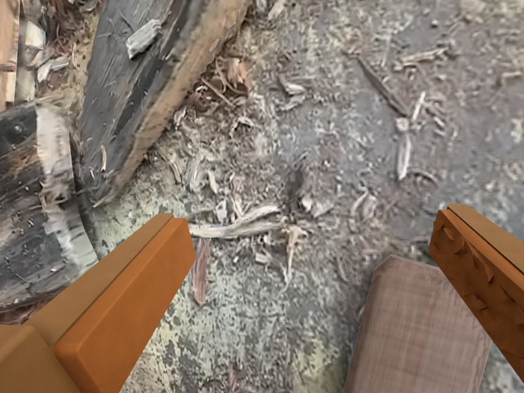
Reaching the wood shavings at (233, 78) means the fingers travel forty-four millimetres to the left, thirty-three millimetres up and one hundred twenty-eight millimetres forward.
In the gripper's forward direction, the gap from the tips to the surface at (68, 202) measures one hundred eleven millimetres.
I need to move sideways to line up with the surface at (68, 202), and the move is one hundred sixty-five millimetres to the left.
